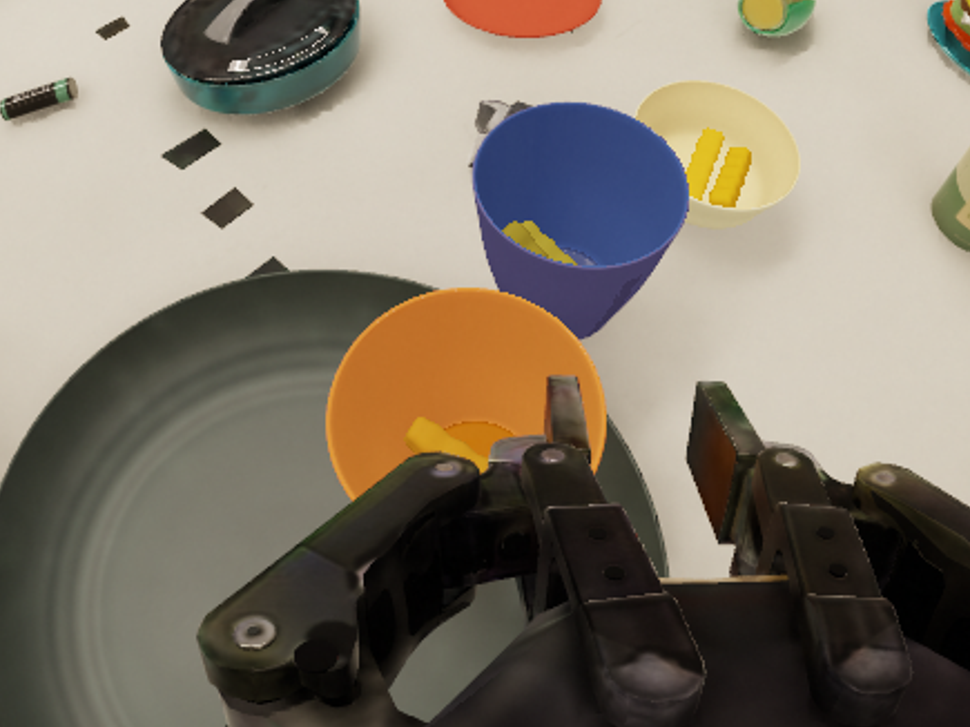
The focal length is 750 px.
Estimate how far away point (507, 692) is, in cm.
8.0
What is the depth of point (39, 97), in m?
0.38
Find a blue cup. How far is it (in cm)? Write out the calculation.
Position in the image: (583, 166)
Edges: (479, 149), (659, 262)
Span in pixels = sqrt((659 - 479)^2 + (262 - 149)^2) = 213 px
True span ≈ 7.7 cm
Depth = focal length * true span / span in pixels = 750 * 7.7 / 213 = 27.1 cm
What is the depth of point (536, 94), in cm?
38.3
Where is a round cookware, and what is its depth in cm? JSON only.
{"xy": [319, 5], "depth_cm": 36.9}
